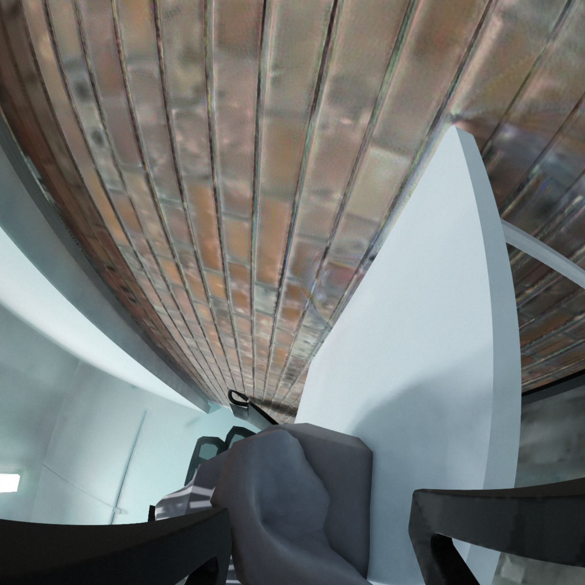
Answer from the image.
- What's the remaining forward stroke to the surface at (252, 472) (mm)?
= 52
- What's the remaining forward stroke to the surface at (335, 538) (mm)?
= 97
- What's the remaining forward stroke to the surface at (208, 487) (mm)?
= 103
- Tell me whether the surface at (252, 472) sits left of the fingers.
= yes
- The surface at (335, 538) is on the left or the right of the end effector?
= right
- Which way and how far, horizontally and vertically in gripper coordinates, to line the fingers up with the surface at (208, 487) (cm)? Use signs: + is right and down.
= [-6.2, 4.2]
